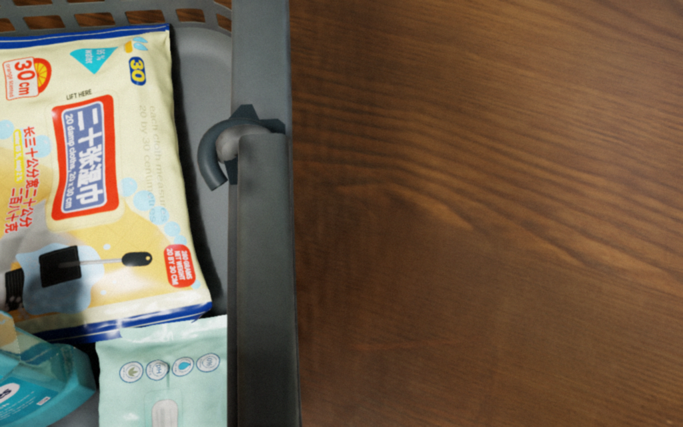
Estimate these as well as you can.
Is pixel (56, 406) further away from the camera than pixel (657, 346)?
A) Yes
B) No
B
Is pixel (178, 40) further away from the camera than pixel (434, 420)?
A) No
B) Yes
B
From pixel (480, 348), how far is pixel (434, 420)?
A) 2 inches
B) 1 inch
A
